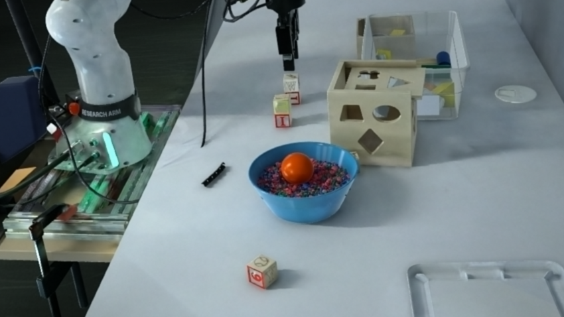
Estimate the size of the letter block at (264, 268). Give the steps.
True size: about 5.0 cm
Edge pixels: (249, 282), (275, 260)
Size in pixels = sqrt((275 - 249)^2 + (282 - 260)^2) = 34 px
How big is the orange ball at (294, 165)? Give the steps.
True size: about 5.2 cm
Edge pixels: (286, 157), (309, 180)
Size in pixels = sqrt((309 - 286)^2 + (180 - 157)^2) = 33 px
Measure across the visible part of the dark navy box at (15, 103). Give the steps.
True size: about 16.4 cm
Edge pixels: (13, 76), (19, 153)
Size in pixels = sqrt((19 - 13)^2 + (153 - 76)^2) = 77 px
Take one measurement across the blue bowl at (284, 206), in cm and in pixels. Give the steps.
True size: about 16.4 cm
Edge pixels: (250, 182), (352, 182)
Size in pixels = 352 - 250 = 102 px
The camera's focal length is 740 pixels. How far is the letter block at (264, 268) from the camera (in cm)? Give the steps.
Distance from the camera = focal length * true size / size in pixels = 740 * 5.0 / 34 = 108.8 cm
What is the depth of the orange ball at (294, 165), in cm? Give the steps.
Distance from the camera = focal length * true size / size in pixels = 740 * 5.2 / 33 = 116.6 cm
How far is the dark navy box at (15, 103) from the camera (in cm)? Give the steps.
Distance from the camera = focal length * true size / size in pixels = 740 * 16.4 / 77 = 157.6 cm
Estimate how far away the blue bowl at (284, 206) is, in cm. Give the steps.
Distance from the camera = focal length * true size / size in pixels = 740 * 16.4 / 102 = 119.0 cm
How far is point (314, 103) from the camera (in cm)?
154.5
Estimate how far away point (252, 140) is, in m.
1.425
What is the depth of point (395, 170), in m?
1.273
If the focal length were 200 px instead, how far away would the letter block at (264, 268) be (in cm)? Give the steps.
Distance from the camera = focal length * true size / size in pixels = 200 * 5.0 / 34 = 29.4 cm
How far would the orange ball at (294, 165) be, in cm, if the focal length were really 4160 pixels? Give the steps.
Distance from the camera = focal length * true size / size in pixels = 4160 * 5.2 / 33 = 655.5 cm
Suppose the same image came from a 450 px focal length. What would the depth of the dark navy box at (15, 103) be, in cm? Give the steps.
Distance from the camera = focal length * true size / size in pixels = 450 * 16.4 / 77 = 95.8 cm
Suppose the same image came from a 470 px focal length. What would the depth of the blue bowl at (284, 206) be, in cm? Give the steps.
Distance from the camera = focal length * true size / size in pixels = 470 * 16.4 / 102 = 75.6 cm
